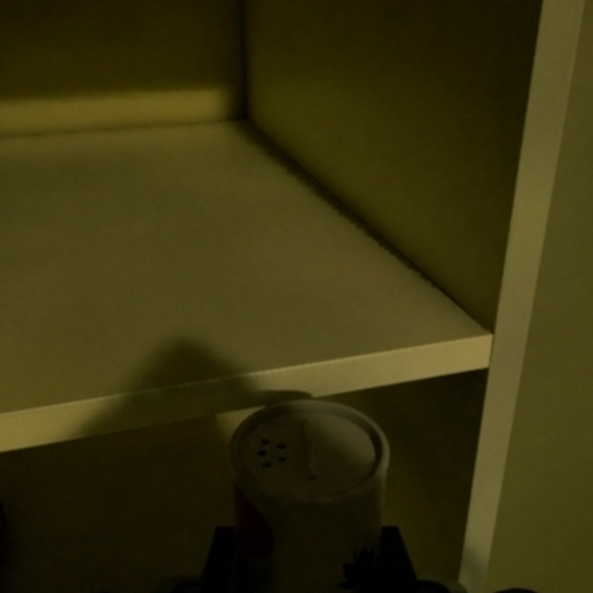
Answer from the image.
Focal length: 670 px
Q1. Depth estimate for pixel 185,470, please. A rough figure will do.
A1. 44 cm

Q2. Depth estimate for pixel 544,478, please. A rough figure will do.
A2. 87 cm

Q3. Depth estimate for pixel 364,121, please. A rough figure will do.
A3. 31 cm

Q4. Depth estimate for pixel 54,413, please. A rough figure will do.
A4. 19 cm

